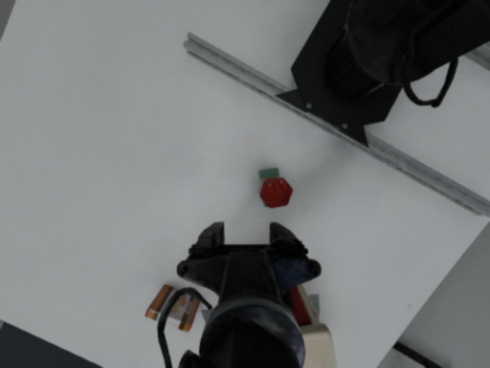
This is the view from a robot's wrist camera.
- the red hexagonal block at 268,188 grasp width: 1.8 inches
- the red hexagonal block at 268,188 z-depth: 7.3 inches
